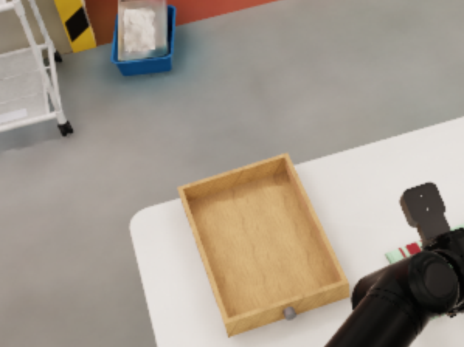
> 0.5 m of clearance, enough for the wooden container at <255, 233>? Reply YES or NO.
YES
